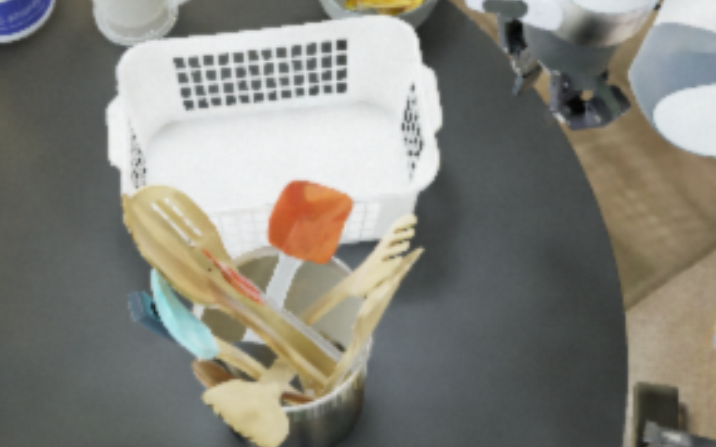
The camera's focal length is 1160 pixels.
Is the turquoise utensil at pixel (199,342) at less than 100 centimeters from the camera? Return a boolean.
true
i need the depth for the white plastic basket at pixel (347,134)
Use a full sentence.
Seen from the camera, the white plastic basket at pixel (347,134) lies at a depth of 117.8 centimeters.
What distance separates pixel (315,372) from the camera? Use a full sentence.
Pixel (315,372) sits 98.5 centimeters from the camera.
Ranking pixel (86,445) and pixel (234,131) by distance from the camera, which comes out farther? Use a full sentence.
Depth comparison of pixel (86,445) and pixel (234,131): the farther is pixel (234,131).
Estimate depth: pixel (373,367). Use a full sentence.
The distance from the camera to pixel (373,367) is 105.9 centimeters.
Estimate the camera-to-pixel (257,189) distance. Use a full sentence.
Along the camera's viewing axis, pixel (257,189) is 114.7 centimeters out.
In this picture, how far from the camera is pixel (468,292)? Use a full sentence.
The range from the camera to pixel (468,292) is 109.6 centimeters.
